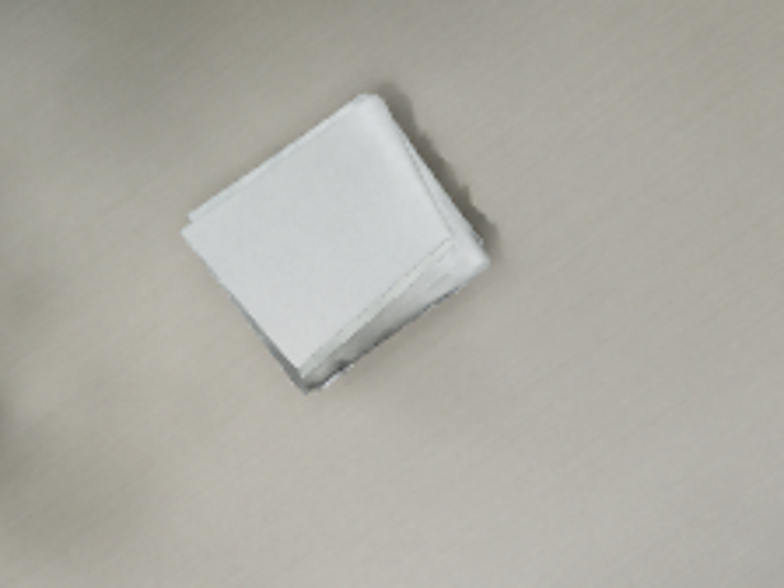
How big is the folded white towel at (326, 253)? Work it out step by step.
Real size ≈ 18.2 cm
Edge pixels: (241, 314), (433, 178)
Size in the image = √((433 − 241)² + (314 − 178)²) = 235 px
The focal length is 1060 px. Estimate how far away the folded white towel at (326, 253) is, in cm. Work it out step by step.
Distance from the camera = focal length × real size / size in the image = 1060 × 18.2 / 235 = 82.1 cm
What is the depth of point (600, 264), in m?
0.833
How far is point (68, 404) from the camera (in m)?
0.881
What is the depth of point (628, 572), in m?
0.799
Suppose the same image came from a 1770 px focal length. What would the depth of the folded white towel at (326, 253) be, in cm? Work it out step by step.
Distance from the camera = focal length × real size / size in the image = 1770 × 18.2 / 235 = 137.1 cm
